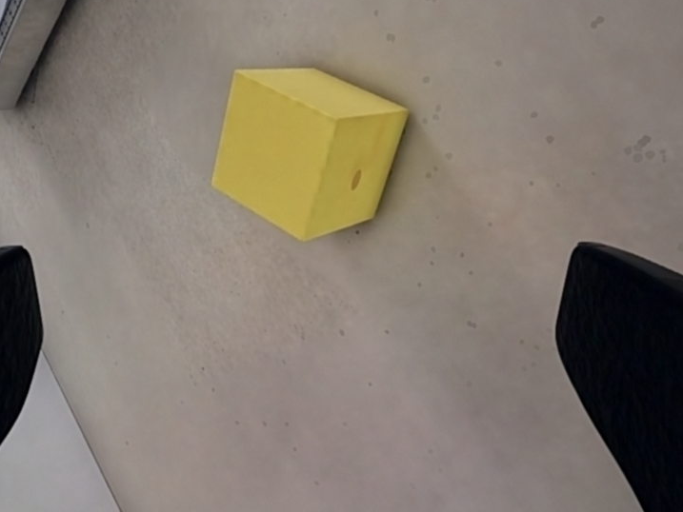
the yellow cube near (291, 148) depth (centimetres) = 28.3
depth at the point at (592, 336) (centimetres) = 11.3
farther from lens, the point at (431, 285) or the point at (105, 308) = point at (105, 308)
direct distance the point at (592, 336)–the yellow cube near (291, 148) (centimetres) = 19.0
the point at (283, 176) or the point at (653, 329) farther away = point at (283, 176)
the point at (506, 111) depth (centimetres) = 28.9
the point at (643, 115) range from camera (centimetres) = 26.0
d(the point at (105, 308), the point at (653, 329)) (centimetres) = 46.6
